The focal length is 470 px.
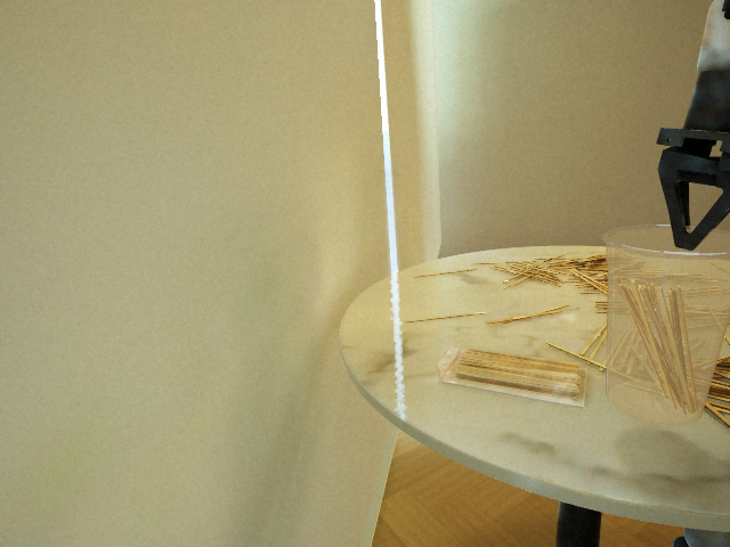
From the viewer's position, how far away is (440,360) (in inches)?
24.52

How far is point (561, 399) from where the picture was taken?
0.520 metres

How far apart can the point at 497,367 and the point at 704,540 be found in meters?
0.770

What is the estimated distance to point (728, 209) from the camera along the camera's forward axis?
0.390 meters

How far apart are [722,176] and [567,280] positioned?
20.06 inches

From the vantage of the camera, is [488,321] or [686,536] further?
[686,536]

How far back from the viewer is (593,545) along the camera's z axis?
2.733 ft

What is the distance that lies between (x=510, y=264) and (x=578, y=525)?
488 mm

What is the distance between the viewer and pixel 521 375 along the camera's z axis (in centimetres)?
55.8

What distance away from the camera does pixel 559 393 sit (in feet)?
1.728

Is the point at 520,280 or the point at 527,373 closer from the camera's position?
the point at 527,373

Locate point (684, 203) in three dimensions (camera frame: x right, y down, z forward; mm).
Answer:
(289, -63, 426)

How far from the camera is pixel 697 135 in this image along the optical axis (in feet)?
1.197

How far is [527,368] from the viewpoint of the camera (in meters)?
0.569

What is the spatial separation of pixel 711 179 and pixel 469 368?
0.315 meters

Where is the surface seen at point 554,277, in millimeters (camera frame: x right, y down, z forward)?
(357, 8, 889)

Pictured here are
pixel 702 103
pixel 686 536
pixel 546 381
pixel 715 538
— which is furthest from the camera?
pixel 686 536
